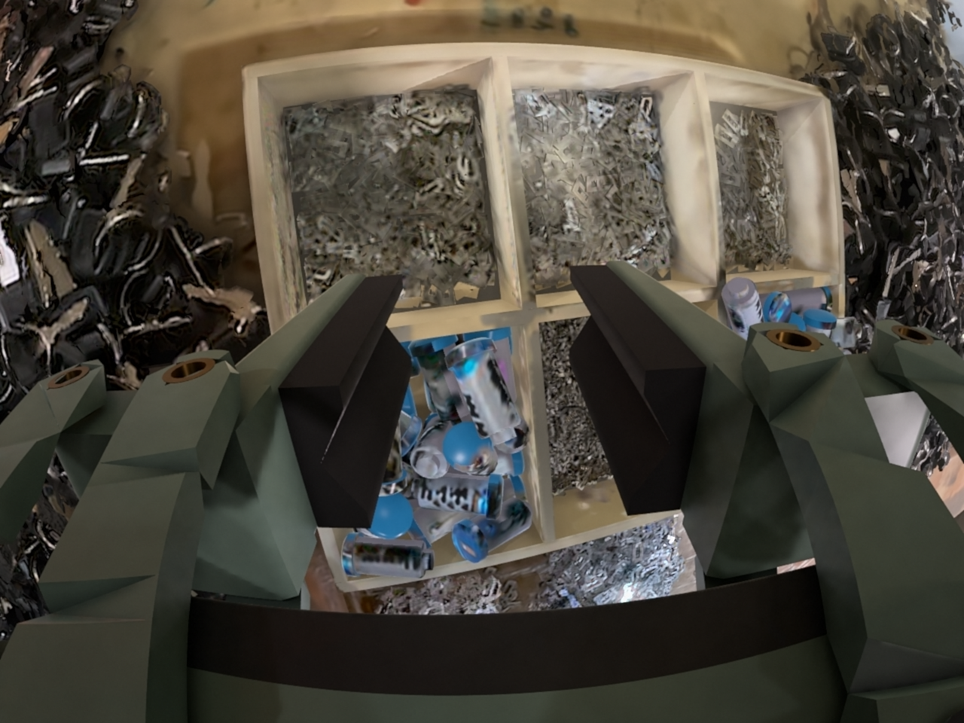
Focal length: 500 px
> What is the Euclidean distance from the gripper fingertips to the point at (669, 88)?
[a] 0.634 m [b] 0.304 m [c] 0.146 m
c
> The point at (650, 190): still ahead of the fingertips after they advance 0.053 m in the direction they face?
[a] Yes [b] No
a
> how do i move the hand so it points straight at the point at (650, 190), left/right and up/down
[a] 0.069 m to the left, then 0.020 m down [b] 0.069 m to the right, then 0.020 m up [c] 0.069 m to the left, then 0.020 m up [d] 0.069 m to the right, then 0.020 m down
b
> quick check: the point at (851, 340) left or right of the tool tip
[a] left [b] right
b
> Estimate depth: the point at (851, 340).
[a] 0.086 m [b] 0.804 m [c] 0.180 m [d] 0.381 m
c
